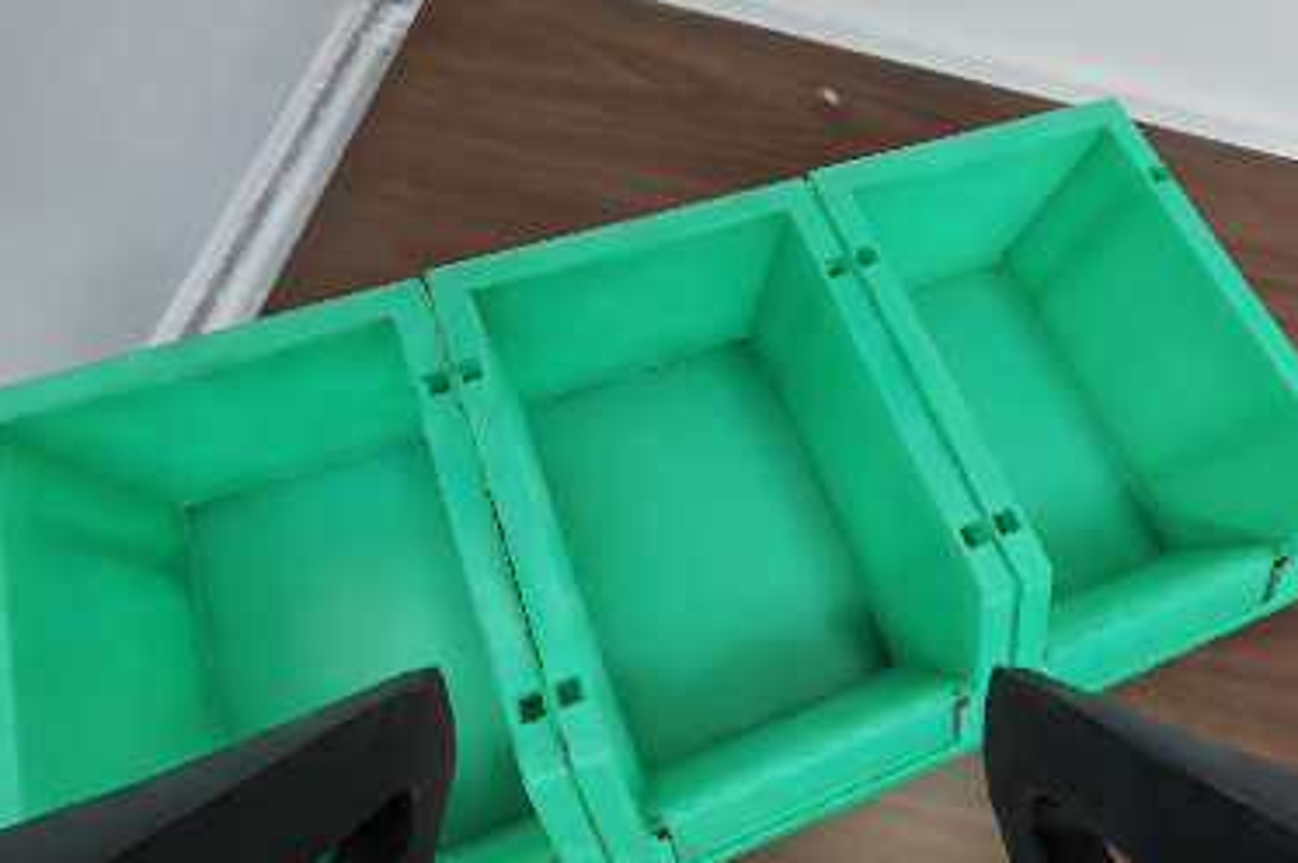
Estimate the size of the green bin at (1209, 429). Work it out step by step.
Real span ≈ 18.4 cm
Edge pixels: (1005, 125), (1219, 636)
Apparent span = sqrt((1219 - 1005)^2 + (636 - 125)^2) = 554 px
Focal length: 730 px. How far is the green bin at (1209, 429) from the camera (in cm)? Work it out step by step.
Distance from the camera = focal length * real span / apparent span = 730 * 18.4 / 554 = 24.2 cm
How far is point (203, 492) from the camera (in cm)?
25.4
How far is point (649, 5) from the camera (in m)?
0.360
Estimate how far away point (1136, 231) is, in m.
0.254
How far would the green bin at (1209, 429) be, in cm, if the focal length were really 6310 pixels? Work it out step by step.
Distance from the camera = focal length * real span / apparent span = 6310 * 18.4 / 554 = 209.6 cm
